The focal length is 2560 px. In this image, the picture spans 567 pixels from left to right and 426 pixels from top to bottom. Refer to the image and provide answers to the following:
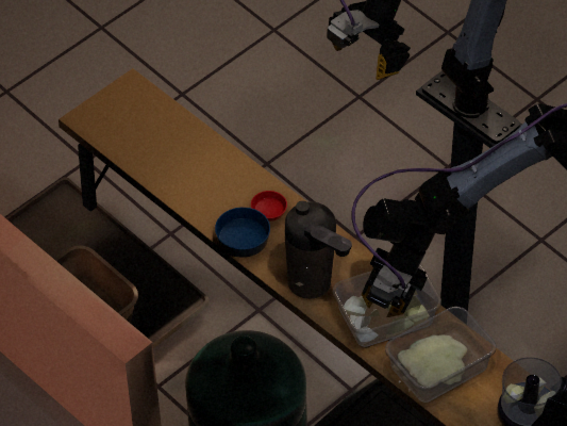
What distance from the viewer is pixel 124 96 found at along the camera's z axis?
4.916 metres

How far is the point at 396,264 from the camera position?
4469mm

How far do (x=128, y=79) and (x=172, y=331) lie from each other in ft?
3.569

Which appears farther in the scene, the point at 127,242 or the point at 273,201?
the point at 127,242

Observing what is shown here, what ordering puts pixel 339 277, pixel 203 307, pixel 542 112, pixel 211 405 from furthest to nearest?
pixel 203 307
pixel 211 405
pixel 339 277
pixel 542 112

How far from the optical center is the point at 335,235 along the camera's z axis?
443.6cm

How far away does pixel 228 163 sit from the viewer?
480.6 cm

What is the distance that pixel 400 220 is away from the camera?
4404mm

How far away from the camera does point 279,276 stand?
4631mm

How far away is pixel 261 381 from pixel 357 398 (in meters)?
0.218

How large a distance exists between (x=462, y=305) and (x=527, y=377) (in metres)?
0.961

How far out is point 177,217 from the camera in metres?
4.735

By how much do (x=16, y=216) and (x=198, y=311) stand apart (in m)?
0.527

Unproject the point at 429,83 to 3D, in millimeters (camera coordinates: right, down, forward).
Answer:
(279, -247, 4906)

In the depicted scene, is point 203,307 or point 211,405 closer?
point 211,405

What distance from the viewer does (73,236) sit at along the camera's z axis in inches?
239.16

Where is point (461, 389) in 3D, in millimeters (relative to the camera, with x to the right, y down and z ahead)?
(310, 307, 4469)
